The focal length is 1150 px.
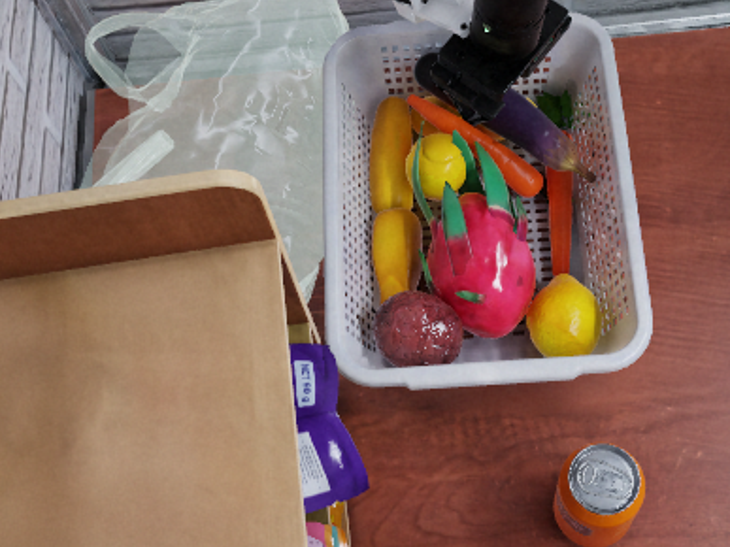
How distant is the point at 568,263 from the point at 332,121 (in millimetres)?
251

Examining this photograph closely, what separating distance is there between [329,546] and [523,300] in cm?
29.6

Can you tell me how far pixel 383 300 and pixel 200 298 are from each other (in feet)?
1.055

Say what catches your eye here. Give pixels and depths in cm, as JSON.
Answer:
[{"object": "purple eggplant", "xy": [532, 125], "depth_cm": 102.2}, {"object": "pink red fruit", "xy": [480, 281], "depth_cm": 96.7}, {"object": "dark red round fruit", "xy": [412, 332], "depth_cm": 95.5}]

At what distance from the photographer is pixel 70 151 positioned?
1176 millimetres

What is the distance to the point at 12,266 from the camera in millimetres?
737

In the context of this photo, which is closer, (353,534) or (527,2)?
(527,2)

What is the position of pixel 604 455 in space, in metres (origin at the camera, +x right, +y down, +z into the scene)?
(0.184, 0.139, 0.877)

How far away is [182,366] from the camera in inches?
28.12

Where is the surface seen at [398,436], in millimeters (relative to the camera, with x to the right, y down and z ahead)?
(30, 144, 1015)

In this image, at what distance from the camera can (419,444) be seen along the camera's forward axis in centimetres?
101.0

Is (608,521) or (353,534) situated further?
(353,534)

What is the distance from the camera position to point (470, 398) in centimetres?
102.1

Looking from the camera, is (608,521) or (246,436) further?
(608,521)

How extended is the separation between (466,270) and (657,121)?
0.943 ft

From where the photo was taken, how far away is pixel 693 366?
1012 mm

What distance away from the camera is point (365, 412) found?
3.368 feet

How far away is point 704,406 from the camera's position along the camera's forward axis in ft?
3.271
